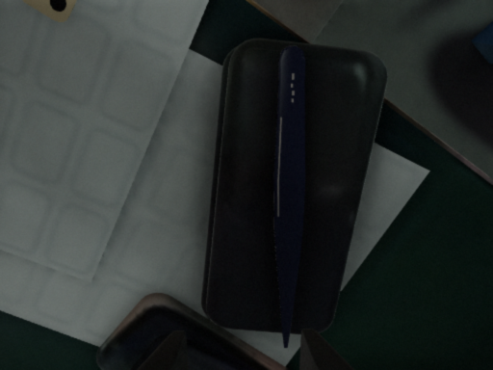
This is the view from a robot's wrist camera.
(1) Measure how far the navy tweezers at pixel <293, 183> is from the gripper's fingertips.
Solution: 7.4cm.
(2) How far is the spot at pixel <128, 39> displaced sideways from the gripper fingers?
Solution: Left 4.0cm.
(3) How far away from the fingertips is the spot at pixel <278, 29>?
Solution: 11.6cm.
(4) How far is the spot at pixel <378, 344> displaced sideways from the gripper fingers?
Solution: Right 6.6cm.
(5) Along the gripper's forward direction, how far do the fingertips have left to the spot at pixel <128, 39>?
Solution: 9.3cm.
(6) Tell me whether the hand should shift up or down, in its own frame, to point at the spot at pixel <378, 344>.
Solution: Down.
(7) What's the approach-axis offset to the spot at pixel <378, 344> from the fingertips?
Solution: 9.8cm.
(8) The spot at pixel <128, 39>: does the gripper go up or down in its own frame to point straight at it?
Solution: Up.
